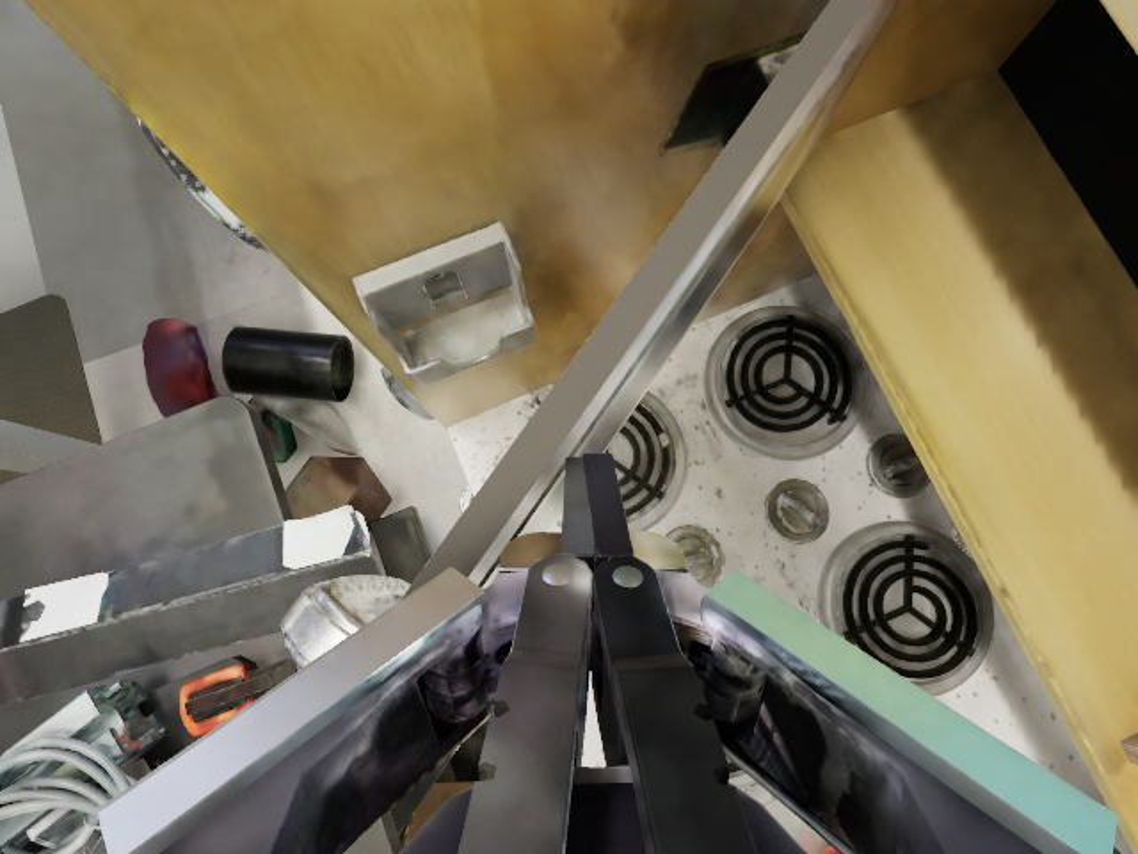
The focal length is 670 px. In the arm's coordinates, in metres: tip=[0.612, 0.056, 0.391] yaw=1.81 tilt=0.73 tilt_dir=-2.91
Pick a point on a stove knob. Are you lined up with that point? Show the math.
Stove knob: at (806, 513)
Going straight down, the gripper lands at: (574, 545)
Offset right in the picture ≈ 0.183 m
Offset up in the picture ≈ 0.023 m
Picture right, in the arm's axes = (cos(yaw), sin(yaw)) = (cos(1.81), sin(1.81)) = (-0.237, 0.972)
Picture up, in the arm's axes = (-sin(yaw), cos(yaw)) = (-0.972, -0.237)
Move = offset right · picture right + offset up · picture up = 0.183 · (-0.237, 0.972) + 0.023 · (-0.972, -0.237) = (-0.066, 0.172) m
New position = tip + move = (0.612, 0.056) + (-0.066, 0.172) = (0.546, 0.228) m
Distance to move = √((-0.066)² + 0.172²) = 0.184 m
Lined up (within 0.02 m)? 0.184 ≥ 0.02, so no
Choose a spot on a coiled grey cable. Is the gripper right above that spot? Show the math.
Coiled grey cable: at (36, 796)
Going straight down, the gripper lands at: (574, 545)
Offset right in the picture ≈ -0.262 m
Offset up in the picture ≈ -0.124 m
Picture right, in the arm's axes = (cos(yaw), sin(yaw)) = (cos(1.81), sin(1.81)) = (-0.237, 0.972)
Picture up, in the arm's axes = (-sin(yaw), cos(yaw)) = (-0.972, -0.237)
Move = offset right · picture right + offset up · picture up = -0.262 · (-0.237, 0.972) + (-0.124) · (-0.972, -0.237) = (0.183, -0.225) m
New position = tip + move = (0.612, 0.056) + (0.183, -0.225) = (0.795, -0.169) m
Distance to move = √(0.183² + (-0.225)²) = 0.290 m
Lined up (within 0.02 m)? 0.290 ≥ 0.02, so no
